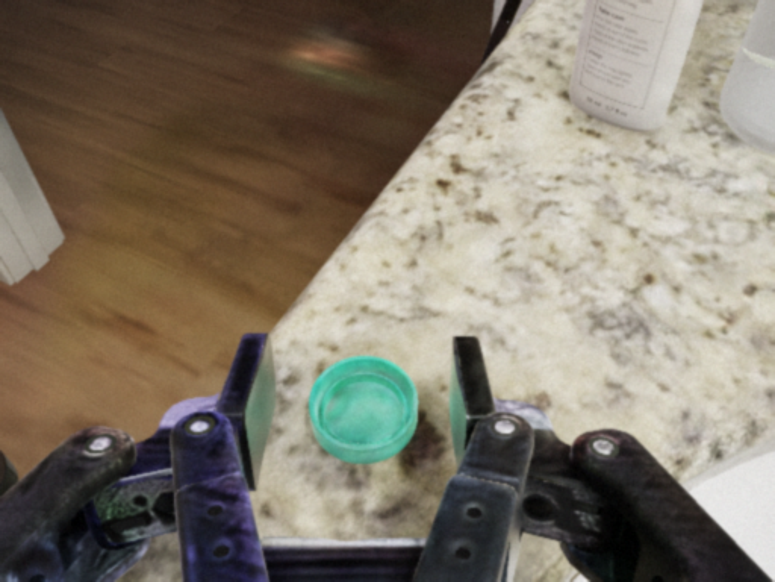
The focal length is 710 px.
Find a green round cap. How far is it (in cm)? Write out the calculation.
Location: (368, 396)
Endpoints: (308, 409), (417, 409)
Apparent span = 417 - 308 = 109 px
Actual span ≈ 3.0 cm
Depth = focal length × actual span / apparent span = 710 × 3.0 / 109 = 19.5 cm
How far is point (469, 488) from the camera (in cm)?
11.9
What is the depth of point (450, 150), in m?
0.284
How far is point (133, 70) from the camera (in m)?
1.835
